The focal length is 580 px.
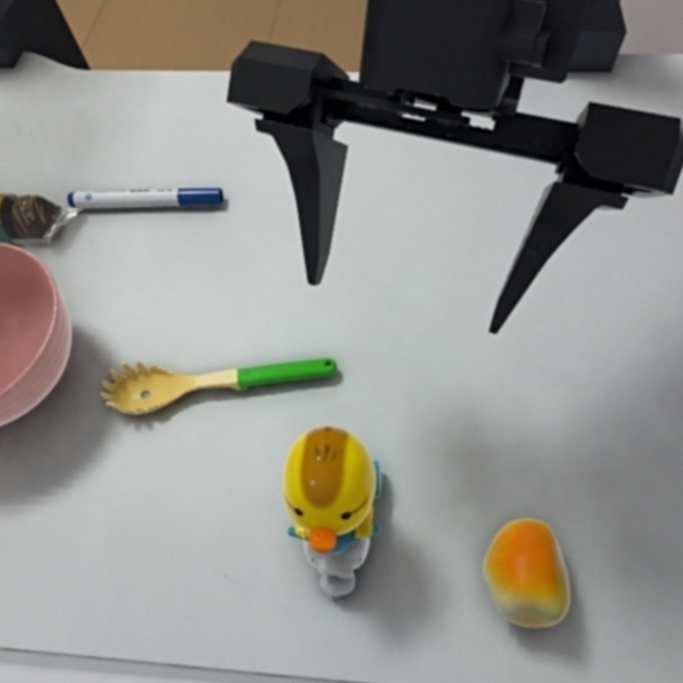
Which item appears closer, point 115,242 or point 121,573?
point 121,573

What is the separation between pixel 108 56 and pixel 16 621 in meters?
1.932

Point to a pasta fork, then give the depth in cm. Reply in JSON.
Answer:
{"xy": [144, 380], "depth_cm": 45.4}

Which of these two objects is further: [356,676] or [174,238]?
[174,238]

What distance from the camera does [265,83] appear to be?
0.793 ft

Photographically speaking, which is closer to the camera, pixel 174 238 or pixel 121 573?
pixel 121 573

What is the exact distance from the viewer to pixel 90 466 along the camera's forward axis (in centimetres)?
42.8

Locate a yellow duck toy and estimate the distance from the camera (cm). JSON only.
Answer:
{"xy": [339, 515], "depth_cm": 30.1}

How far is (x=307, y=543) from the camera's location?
35.8cm

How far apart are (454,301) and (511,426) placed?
114 millimetres

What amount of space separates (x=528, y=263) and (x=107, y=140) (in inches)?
19.90

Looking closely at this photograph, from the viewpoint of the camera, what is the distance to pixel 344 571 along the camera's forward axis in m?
0.343

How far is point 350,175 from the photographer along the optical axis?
551 mm

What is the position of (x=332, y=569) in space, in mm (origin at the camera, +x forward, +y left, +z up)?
(343, 5, -135)

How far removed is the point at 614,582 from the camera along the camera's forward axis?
1.204 feet

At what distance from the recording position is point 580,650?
35.0cm

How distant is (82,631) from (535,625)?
0.283m

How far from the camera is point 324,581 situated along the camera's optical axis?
361mm

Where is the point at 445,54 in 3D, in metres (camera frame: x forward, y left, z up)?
(0.176, -0.032, 0.088)
